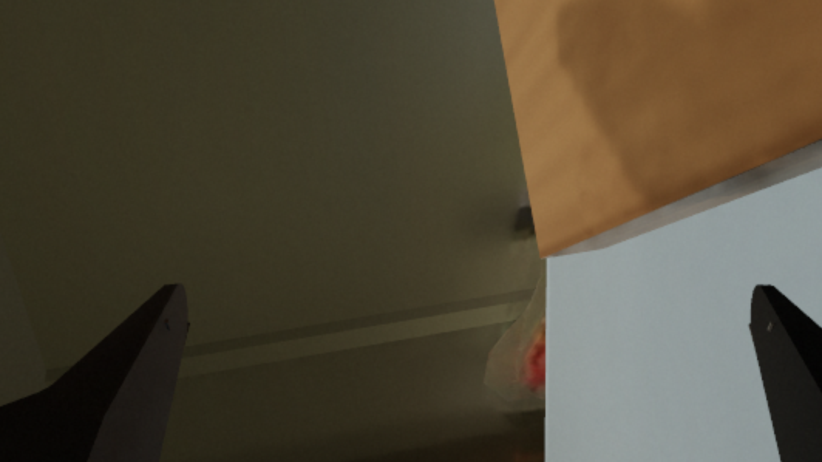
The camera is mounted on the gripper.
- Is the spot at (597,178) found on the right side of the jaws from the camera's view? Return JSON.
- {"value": true}
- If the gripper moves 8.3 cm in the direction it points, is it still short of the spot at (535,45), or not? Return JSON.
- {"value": false}
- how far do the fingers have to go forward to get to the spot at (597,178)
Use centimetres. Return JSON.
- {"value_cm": 1.1}
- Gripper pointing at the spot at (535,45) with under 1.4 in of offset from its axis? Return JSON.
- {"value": true}
